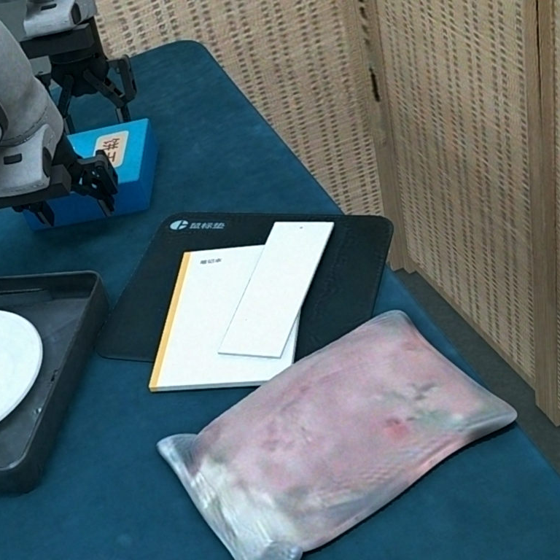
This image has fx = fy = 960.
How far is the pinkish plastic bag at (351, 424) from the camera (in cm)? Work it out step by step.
True size ≈ 27.1 cm
Opposite edges: (202, 516), (452, 363)
Size in pixels = √((452 - 202)² + (516 - 363)²) = 293 px
Distance from the camera = focal length × true size / size in pixels = 960 × 27.1 / 293 = 88.8 cm
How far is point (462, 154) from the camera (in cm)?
157.6
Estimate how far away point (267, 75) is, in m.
1.73
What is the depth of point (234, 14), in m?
1.64
